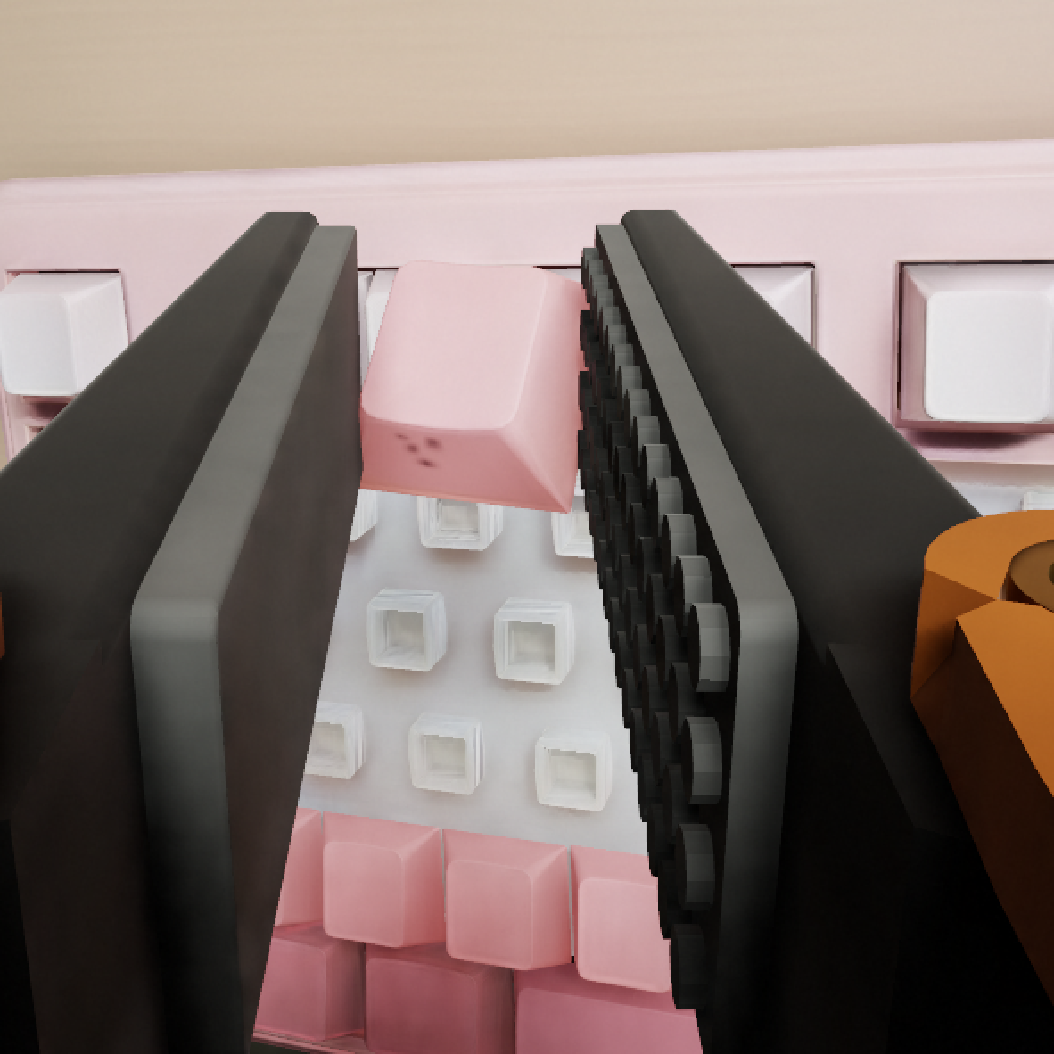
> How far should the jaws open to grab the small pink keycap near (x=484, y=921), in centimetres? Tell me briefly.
The small pink keycap near (x=484, y=921) measures 1.7 centimetres across.
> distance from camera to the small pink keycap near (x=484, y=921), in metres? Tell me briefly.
The camera is separated from the small pink keycap near (x=484, y=921) by 0.197 metres.
